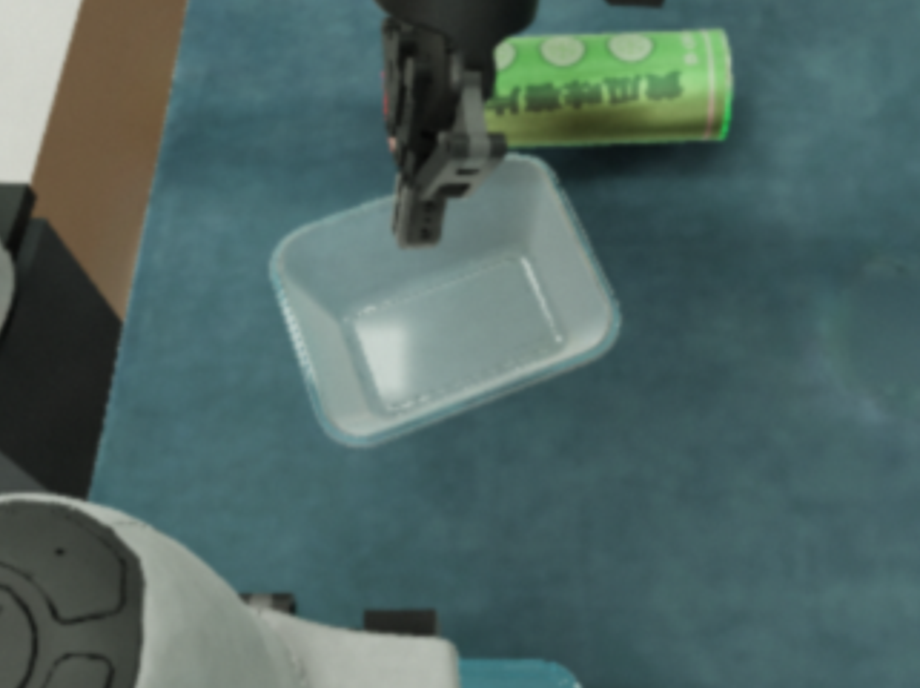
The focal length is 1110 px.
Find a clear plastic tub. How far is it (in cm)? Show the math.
Pixel: (382, 351)
Opposite edges: (295, 352), (587, 243)
Apparent size = √((587 - 295)² + (352 - 243)²) = 312 px
Physical size ≈ 14.6 cm
Distance = focal length × physical size / apparent size = 1110 × 14.6 / 312 = 51.9 cm
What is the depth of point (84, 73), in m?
1.404
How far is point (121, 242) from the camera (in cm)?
128.1
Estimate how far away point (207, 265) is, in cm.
66.4
